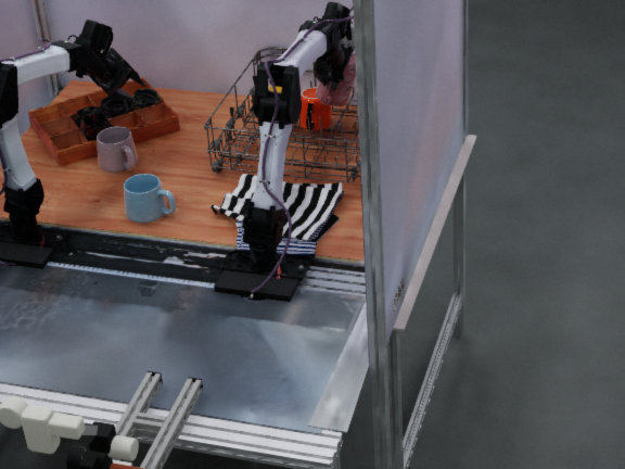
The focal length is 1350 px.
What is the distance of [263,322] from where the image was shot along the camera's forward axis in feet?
9.716

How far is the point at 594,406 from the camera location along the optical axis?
378.4cm

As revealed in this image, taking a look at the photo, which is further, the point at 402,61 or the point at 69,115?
the point at 69,115

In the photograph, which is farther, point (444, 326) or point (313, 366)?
point (444, 326)

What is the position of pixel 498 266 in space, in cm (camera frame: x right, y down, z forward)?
(59.6, 10.3, 434.5)

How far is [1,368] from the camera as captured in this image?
9.470 ft

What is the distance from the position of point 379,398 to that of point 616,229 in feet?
6.069

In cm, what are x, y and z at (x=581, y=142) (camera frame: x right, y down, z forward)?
(97.5, -33.3, 492.8)

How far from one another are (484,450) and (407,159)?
105.6 cm

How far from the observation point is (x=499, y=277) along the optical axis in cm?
429.8

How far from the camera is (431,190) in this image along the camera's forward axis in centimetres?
329.6

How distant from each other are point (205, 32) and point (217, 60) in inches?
3.51

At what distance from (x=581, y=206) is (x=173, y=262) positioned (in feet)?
6.200

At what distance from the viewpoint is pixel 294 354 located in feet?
9.406

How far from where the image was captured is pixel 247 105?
3.759m

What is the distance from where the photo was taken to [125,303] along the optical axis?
10.004 ft

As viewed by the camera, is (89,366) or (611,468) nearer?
(89,366)
